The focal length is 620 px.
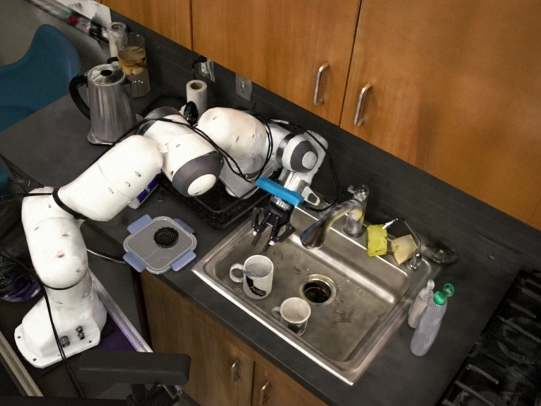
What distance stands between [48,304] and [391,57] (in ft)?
3.031

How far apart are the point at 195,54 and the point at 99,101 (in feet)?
1.179

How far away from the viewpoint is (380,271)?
1847 millimetres

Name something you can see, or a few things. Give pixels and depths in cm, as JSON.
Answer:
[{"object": "faucet spout", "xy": [319, 231], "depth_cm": 160.1}, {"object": "white mug", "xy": [299, 314], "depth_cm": 178.8}, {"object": "black dish rack", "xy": [246, 194], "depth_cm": 179.0}, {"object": "silver kettle", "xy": [110, 79], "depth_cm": 193.2}]

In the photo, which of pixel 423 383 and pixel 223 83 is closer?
pixel 423 383

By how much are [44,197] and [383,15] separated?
789mm

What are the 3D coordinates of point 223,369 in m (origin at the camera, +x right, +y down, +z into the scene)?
(-0.144, 0.513, 1.905)

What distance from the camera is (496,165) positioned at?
1.207 m

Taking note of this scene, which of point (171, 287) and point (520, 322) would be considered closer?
point (520, 322)

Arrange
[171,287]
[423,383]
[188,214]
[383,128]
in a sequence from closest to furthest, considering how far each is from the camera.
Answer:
[383,128] → [423,383] → [171,287] → [188,214]

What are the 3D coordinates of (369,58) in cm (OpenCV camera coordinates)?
(20.1, -29.4, 125.3)

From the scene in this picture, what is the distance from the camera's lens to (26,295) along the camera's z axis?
1.587m

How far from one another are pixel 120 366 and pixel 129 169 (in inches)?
17.02

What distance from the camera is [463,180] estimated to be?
1.278 meters

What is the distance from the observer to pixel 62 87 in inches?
108.31

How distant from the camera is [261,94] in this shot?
6.493 ft

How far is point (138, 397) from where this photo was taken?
1.016 meters

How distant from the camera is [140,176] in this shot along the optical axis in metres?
1.258
